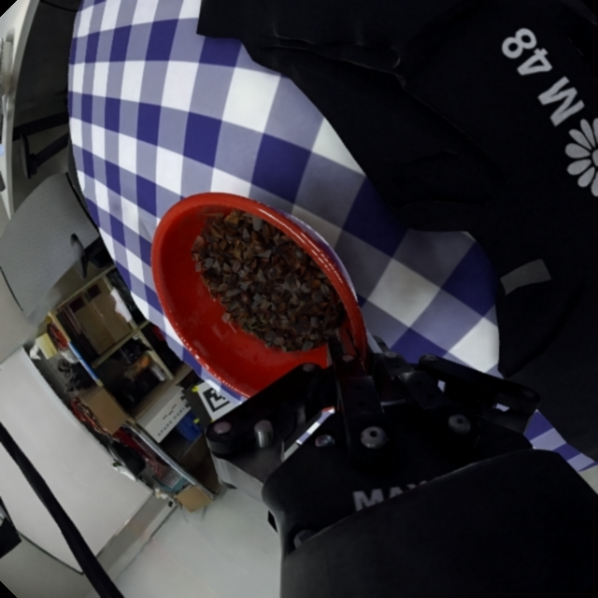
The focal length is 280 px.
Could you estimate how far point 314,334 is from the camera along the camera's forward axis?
0.624 feet

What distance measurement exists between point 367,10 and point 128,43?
26.8cm

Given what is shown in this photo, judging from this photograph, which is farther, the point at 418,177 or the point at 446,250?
the point at 446,250

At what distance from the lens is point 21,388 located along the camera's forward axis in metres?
0.953

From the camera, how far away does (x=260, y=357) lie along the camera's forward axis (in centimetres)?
23.7

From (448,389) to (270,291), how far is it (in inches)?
5.13

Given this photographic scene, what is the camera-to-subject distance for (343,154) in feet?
0.538

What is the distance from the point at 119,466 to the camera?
1.158 m

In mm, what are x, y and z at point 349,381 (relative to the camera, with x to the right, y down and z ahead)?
(18, 30, 97)

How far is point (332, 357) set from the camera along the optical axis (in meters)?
0.137

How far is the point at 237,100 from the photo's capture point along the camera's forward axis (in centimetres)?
17.1

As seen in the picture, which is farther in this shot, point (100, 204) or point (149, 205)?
point (100, 204)

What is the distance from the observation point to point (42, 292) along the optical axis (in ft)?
2.810

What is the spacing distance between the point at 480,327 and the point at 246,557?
1.529 metres

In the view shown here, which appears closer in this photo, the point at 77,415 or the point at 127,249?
the point at 127,249

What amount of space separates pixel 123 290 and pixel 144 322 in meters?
0.219

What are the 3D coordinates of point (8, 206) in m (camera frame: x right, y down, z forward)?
(-1.489, -0.472, 0.847)
